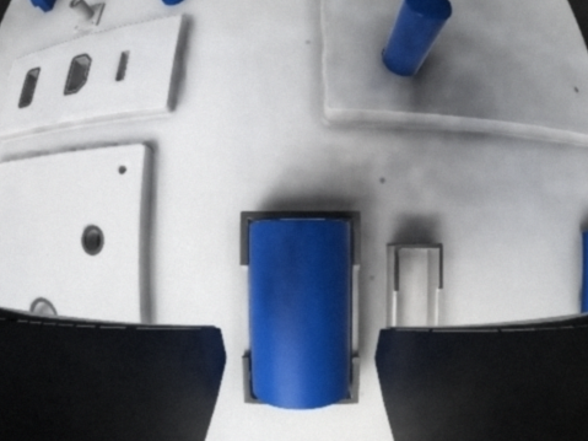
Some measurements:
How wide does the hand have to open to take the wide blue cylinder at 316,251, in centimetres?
3.1 centimeters
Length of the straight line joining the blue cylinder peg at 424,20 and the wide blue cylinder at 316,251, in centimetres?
7.7 centimeters
